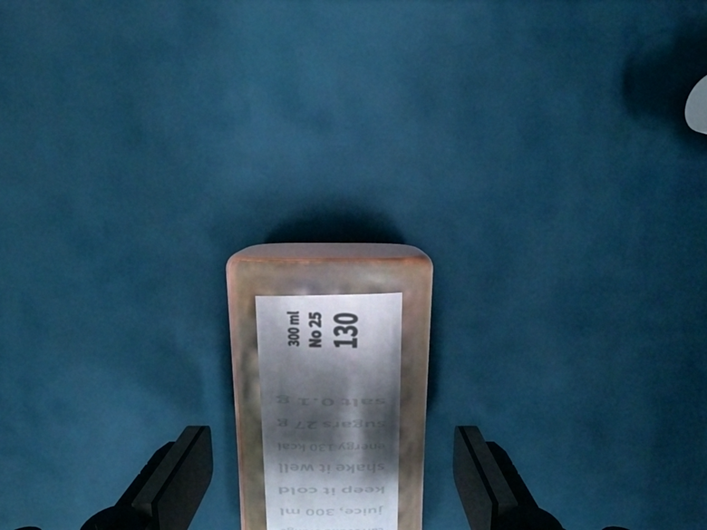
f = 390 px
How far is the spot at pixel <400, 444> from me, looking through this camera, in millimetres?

Around 119 mm.

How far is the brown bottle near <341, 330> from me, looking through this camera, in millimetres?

Around 111 mm.

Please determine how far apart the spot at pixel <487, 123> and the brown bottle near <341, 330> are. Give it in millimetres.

Around 91 mm.

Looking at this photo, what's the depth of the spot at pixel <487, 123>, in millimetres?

Around 140 mm.

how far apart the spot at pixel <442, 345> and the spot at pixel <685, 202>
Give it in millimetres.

Around 104 mm.

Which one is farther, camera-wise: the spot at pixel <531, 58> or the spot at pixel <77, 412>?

The spot at pixel <77, 412>.

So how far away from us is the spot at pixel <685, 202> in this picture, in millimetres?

Around 146 mm.

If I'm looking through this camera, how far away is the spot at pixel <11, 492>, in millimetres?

Around 166 mm.

